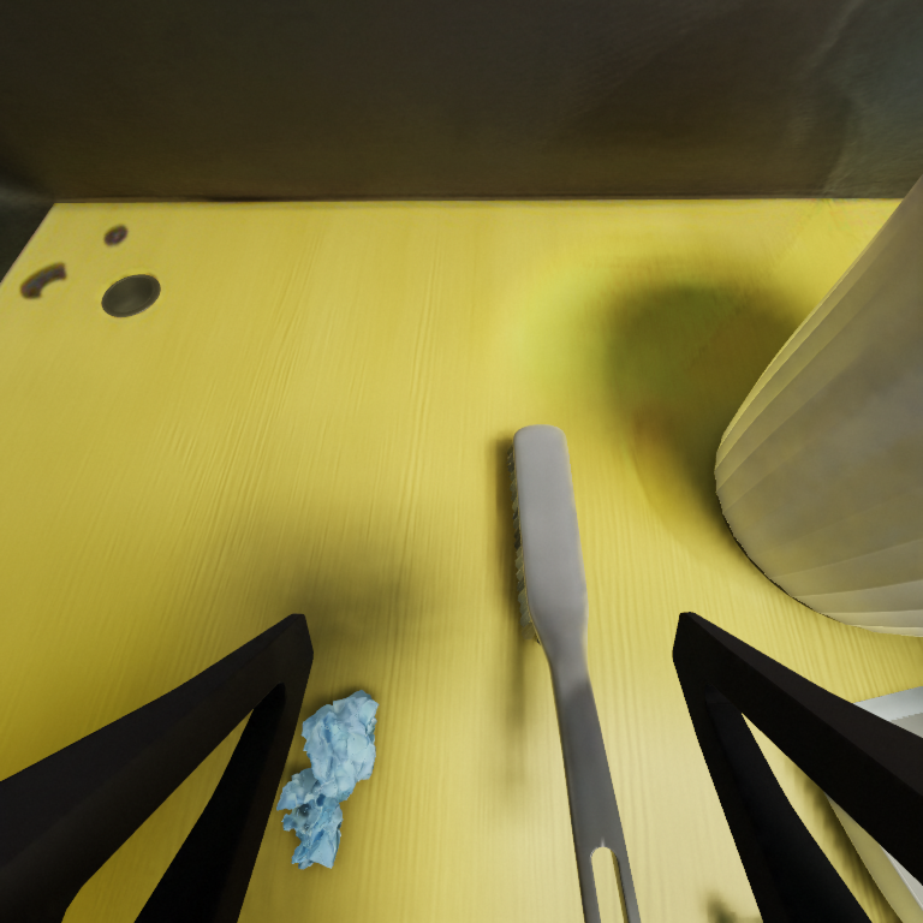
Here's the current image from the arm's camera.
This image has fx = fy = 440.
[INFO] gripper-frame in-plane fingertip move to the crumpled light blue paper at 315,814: left by 88 millimetres, then down by 191 millimetres
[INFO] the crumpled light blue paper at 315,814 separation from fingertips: 218 millimetres
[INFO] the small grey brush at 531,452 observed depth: 283 millimetres
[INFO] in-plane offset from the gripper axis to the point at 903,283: right by 155 millimetres, then up by 75 millimetres
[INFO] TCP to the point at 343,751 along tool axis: 76 millimetres
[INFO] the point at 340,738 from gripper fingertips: 198 millimetres
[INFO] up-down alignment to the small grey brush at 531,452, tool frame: down by 29 millimetres
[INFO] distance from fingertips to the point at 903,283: 201 millimetres
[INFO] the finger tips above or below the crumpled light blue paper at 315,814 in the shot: above
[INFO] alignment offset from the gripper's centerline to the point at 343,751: left by 75 millimetres, then down by 165 millimetres
